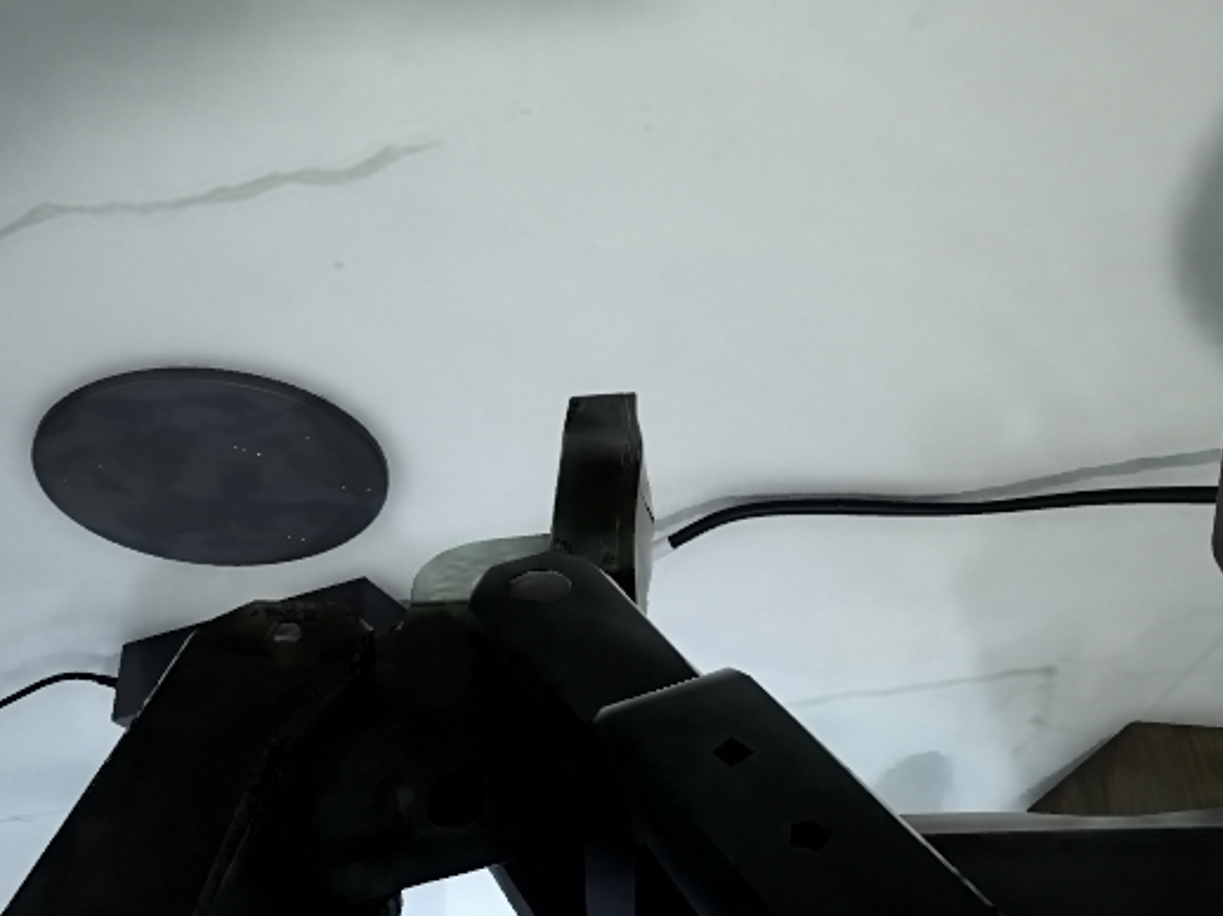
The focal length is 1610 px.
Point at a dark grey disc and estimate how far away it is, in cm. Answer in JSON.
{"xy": [208, 494], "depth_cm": 52.3}
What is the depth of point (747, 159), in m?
0.411
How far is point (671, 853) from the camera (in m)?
0.095
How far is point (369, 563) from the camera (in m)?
0.576
